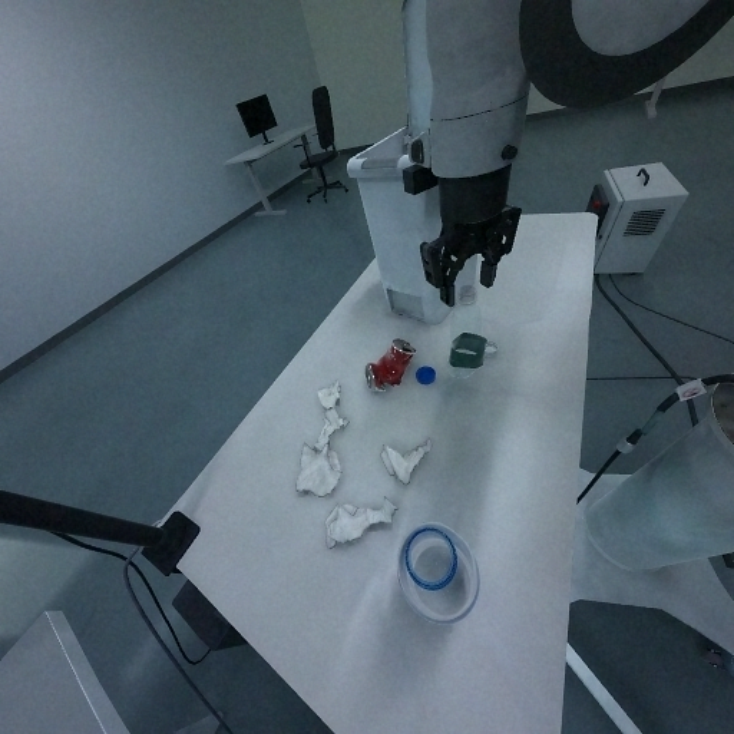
Measured from the camera, the white crumpled tissue near (317, 480) is 0.449 m away.
The 3D distance between the white crumpled tissue near (317, 480) and pixel (316, 631) comes to 0.181 m.
By my estimate, the red crushed can near (389, 369) is 0.558 m from the camera.
Given the control box near (637, 205) and pixel (581, 718), the farther one from the lens is the control box near (637, 205).
